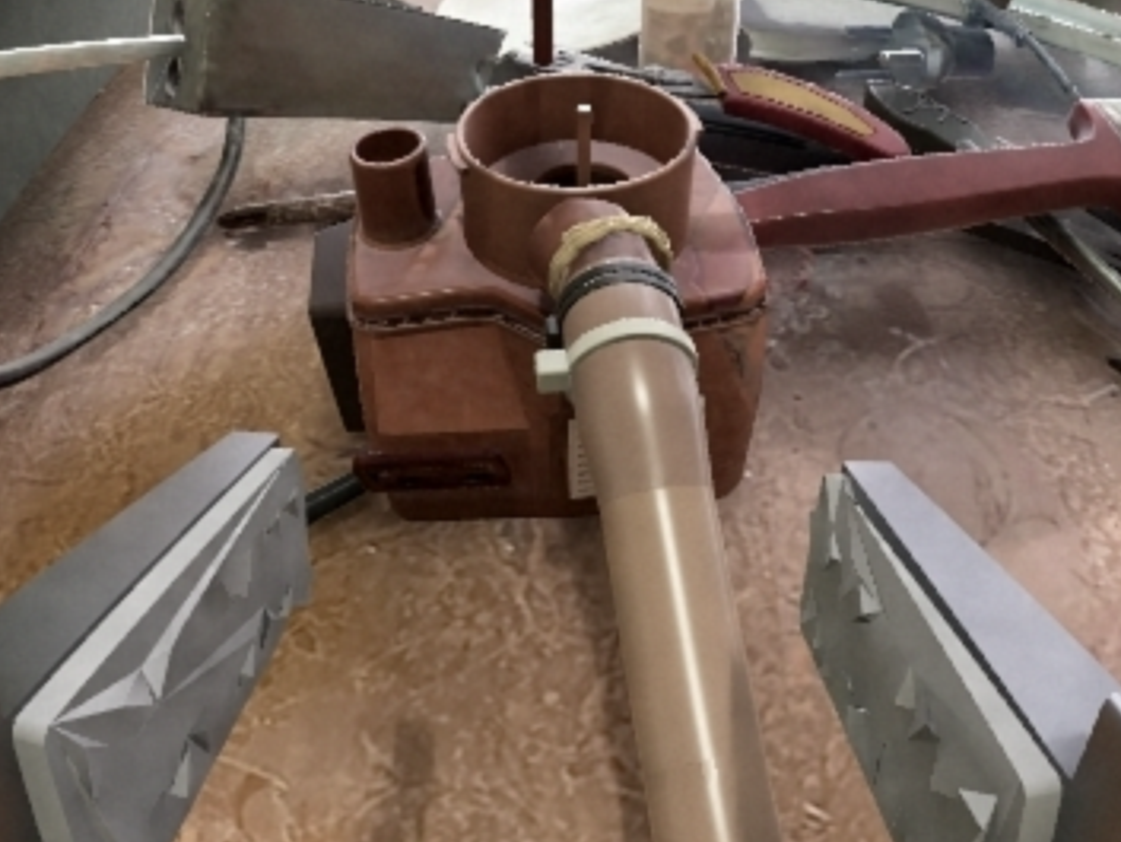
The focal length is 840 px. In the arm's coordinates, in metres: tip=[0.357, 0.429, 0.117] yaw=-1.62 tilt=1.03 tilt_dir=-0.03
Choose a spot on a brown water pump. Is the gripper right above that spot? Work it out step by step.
Brown water pump: pixel (427, 246)
Where the gripper would land: (575, 804)
Gap right in the image ≈ -0.030 m
Gap up in the image ≈ 0.088 m
Image right, in the arm's axes = (cos(yaw), sin(yaw)) = (cos(-1.62), sin(-1.62)) = (-0.049, -0.999)
Image up, in the arm's axes = (-sin(yaw), cos(yaw)) = (0.999, -0.049)
Move = gap right × image right + gap up × image up = -0.030 × (-0.049, -0.999) + 0.088 × (0.999, -0.049) = (0.089, 0.026) m
New position = tip + move = (0.357, 0.429) + (0.089, 0.026) = (0.446, 0.455) m
Length of the move = √(0.089² + 0.026²) = 0.093 m
Lined up (within 0.02 m)? 0.093 ≥ 0.02, so no
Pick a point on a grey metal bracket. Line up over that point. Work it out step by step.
Grey metal bracket: pixel (350, 42)
Where the gripper would land: (575, 804)
Gap right in the image ≈ -0.072 m
Gap up in the image ≈ 0.184 m
Image right, in the arm's axes = (cos(yaw), sin(yaw)) = (cos(-1.62), sin(-1.62)) = (-0.049, -0.999)
Image up, in the arm's axes = (-sin(yaw), cos(yaw)) = (0.999, -0.049)
Move = gap right × image right + gap up × image up = -0.072 × (-0.049, -0.999) + 0.184 × (0.999, -0.049) = (0.187, 0.063) m
New position = tip + move = (0.357, 0.429) + (0.187, 0.063) = (0.544, 0.492) m
Length of the move = √(0.187² + 0.063²) = 0.197 m
Lined up to begin with (within 0.02 m)? 0.197 ≥ 0.02, so no
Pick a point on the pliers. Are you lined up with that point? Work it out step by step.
Pliers: pixel (827, 122)
Where the gripper would land: (575, 804)
Gap right in the image ≈ 0.071 m
Gap up in the image ≈ 0.187 m
Image right, in the arm's axes = (cos(yaw), sin(yaw)) = (cos(-1.62), sin(-1.62)) = (-0.049, -0.999)
Image up, in the arm's axes = (-sin(yaw), cos(yaw)) = (0.999, -0.049)
Move = gap right × image right + gap up × image up = 0.071 × (-0.049, -0.999) + 0.187 × (0.999, -0.049) = (0.183, -0.080) m
New position = tip + move = (0.357, 0.429) + (0.183, -0.080) = (0.540, 0.349) m
Length of the move = √(0.183² + (-0.080)²) = 0.200 m
Lined up (within 0.02 m)? 0.200 ≥ 0.02, so no
